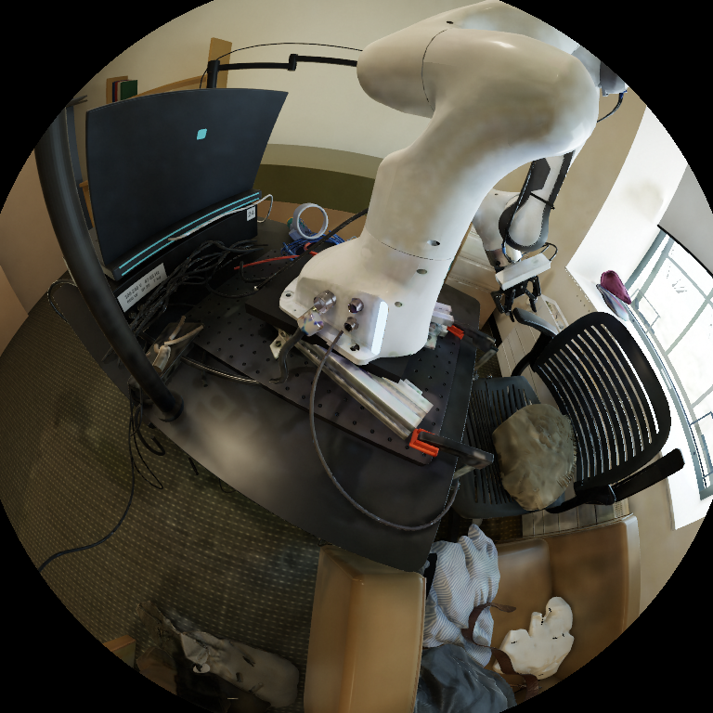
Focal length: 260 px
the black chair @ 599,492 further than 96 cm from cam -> no
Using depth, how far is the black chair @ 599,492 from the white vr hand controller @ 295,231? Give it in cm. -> about 101.7 cm
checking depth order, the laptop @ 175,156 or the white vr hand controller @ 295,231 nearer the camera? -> the laptop
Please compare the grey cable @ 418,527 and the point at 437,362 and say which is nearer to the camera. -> the grey cable @ 418,527
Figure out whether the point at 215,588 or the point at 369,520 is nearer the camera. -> the point at 369,520
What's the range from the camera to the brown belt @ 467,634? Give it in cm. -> about 28.7 cm
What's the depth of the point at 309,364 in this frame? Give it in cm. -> about 38.0 cm
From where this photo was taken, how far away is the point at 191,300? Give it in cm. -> about 43.2 cm
